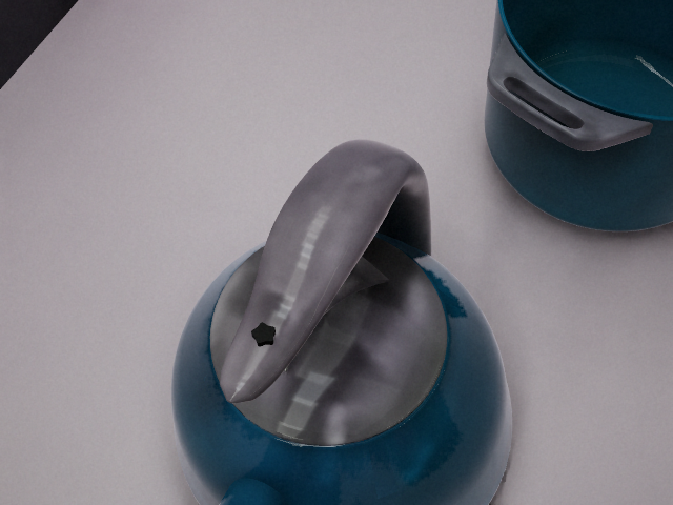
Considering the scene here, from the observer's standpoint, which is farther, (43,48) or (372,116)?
(43,48)

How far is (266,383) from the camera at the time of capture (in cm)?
18.5

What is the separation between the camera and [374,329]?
0.239 meters

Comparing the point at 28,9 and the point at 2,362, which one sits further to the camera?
the point at 28,9

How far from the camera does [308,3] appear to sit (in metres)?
0.417

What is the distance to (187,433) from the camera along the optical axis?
257 mm

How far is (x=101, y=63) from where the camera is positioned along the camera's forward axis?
1.321ft

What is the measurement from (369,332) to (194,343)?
0.060 m

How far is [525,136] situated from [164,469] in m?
0.188

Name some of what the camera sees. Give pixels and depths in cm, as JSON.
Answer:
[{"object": "teal kettle", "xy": [217, 455], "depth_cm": 24.6}]

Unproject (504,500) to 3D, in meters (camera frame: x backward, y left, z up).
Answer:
(-0.289, -0.061, -0.090)

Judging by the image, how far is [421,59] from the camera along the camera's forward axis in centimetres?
39.4

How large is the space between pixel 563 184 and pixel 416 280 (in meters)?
0.099

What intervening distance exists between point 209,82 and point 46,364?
0.157 m

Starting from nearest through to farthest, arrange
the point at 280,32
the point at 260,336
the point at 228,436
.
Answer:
the point at 260,336 < the point at 228,436 < the point at 280,32

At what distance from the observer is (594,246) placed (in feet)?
1.109

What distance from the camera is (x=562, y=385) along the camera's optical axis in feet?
1.013

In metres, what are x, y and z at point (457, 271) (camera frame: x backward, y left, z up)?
(-0.335, -0.051, -0.008)
